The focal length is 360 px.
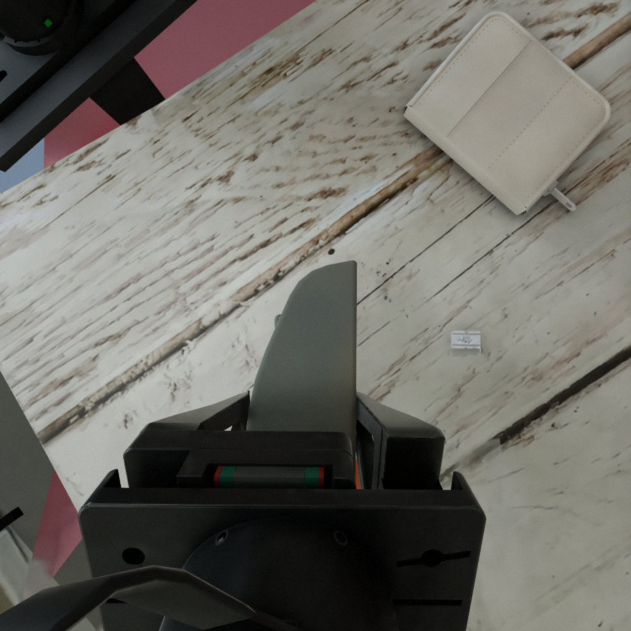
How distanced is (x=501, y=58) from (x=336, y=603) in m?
0.311

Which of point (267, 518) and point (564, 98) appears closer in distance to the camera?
point (267, 518)

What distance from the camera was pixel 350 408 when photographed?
0.549 feet

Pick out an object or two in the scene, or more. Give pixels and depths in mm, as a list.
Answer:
- beige zip wallet (512, 118): 243 mm
- small white label (468, 336): 268 mm

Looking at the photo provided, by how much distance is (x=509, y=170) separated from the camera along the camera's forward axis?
247 mm

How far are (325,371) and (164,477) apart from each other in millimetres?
82

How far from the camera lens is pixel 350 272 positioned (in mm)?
168

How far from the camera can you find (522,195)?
0.814ft

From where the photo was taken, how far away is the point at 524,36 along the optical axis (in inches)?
9.53

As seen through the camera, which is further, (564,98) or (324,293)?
(564,98)

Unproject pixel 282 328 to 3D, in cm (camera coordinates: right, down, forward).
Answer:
(-1.6, 0.6, 16.8)

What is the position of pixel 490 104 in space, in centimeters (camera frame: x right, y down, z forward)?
(11.9, -14.4, 24.4)

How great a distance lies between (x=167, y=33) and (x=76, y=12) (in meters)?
0.510

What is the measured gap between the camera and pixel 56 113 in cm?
27.2

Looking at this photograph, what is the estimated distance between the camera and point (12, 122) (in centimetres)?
26.9

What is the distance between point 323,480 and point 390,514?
0.018 meters

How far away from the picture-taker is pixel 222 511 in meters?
0.087

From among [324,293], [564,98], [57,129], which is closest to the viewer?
[324,293]
